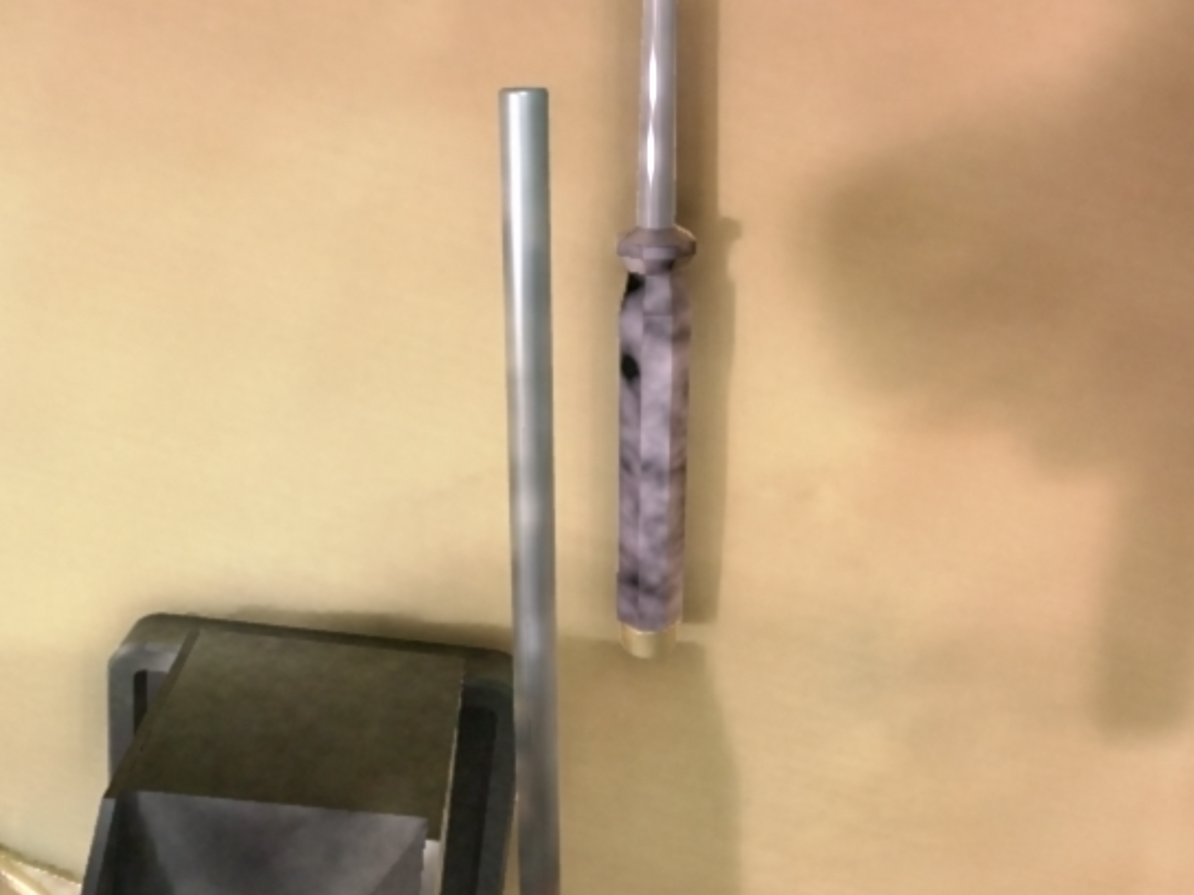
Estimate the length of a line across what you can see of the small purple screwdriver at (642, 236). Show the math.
Physical size ≈ 1.2 cm
Edges: (614, 236), (693, 236)
Size in the image = 693 - 614 = 79 px
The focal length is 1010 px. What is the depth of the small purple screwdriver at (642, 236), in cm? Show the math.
Distance = focal length × physical size / size in the image = 1010 × 1.2 / 79 = 15.3 cm
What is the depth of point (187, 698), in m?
0.16
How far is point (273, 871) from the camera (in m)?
0.14
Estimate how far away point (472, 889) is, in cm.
18.9
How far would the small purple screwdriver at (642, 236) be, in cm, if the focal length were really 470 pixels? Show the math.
Distance = focal length × physical size / size in the image = 470 × 1.2 / 79 = 7.1 cm
